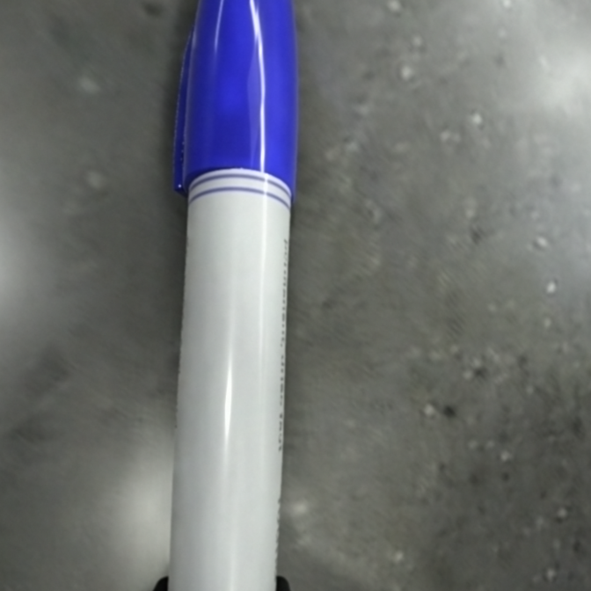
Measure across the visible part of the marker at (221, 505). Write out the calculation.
True size ≈ 1.5 cm
Edge pixels: (171, 503), (279, 508)
Apparent size = √((279 - 171)² + (508 - 503)²) = 108 px
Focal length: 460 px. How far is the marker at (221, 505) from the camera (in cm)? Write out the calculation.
Distance from the camera = focal length × true size / apparent size = 460 × 1.5 / 108 = 6.4 cm
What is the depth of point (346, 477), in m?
0.10
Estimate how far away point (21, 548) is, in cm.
8.1
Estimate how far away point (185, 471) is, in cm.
6.3
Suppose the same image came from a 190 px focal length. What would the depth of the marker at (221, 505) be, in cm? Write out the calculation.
Distance from the camera = focal length × true size / apparent size = 190 × 1.5 / 108 = 2.6 cm
